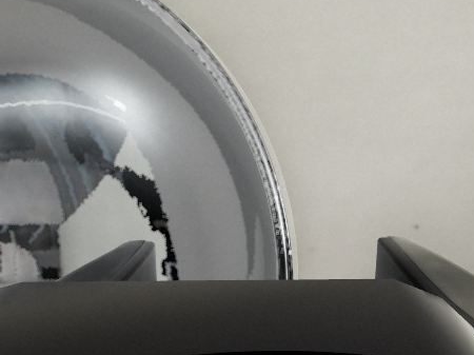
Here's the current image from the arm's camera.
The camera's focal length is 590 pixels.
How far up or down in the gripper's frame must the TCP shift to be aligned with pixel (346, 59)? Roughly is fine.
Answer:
3 cm up
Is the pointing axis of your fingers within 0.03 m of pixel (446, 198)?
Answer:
no
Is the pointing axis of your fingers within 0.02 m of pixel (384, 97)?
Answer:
no
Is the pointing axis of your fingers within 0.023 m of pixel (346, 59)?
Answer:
no
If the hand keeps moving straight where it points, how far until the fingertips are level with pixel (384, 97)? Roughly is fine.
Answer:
6 cm
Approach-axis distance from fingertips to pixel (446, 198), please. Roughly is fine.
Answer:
5 cm
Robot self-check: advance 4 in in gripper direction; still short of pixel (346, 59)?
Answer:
no
